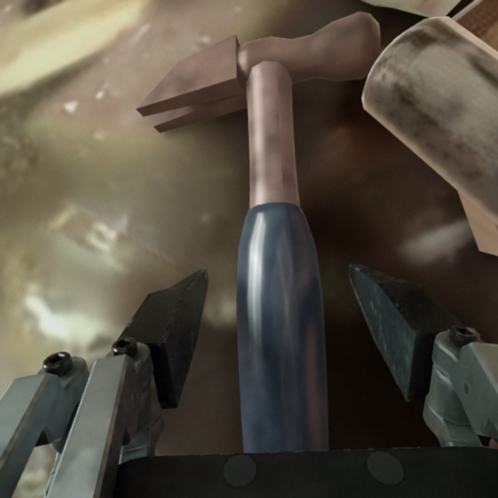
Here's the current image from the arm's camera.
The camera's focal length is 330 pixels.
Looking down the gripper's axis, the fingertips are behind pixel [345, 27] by 0.029 m.
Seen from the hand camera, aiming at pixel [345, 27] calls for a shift up.
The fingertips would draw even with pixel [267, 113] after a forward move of 0.021 m.
